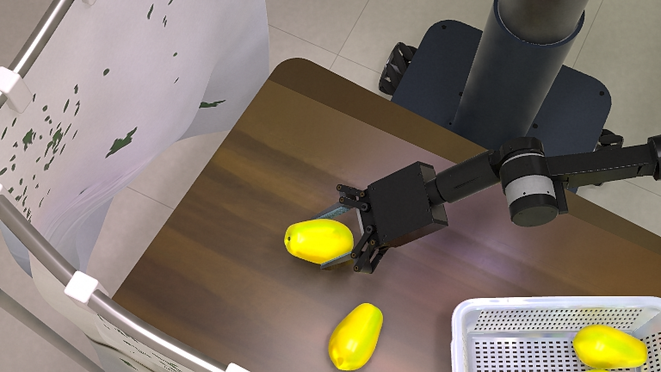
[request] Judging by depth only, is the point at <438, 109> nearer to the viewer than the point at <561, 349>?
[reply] no
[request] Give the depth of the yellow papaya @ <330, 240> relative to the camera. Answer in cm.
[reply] roughly 130 centimeters
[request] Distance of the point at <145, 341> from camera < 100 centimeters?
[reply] yes
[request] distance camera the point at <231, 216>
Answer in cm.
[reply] roughly 146 centimeters
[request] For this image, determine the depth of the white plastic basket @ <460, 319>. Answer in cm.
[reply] roughly 130 centimeters
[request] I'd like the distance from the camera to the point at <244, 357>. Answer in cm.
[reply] roughly 138 centimeters
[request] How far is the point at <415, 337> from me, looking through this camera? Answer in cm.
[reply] roughly 139 centimeters
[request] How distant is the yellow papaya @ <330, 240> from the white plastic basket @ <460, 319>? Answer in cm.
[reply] roughly 23 centimeters
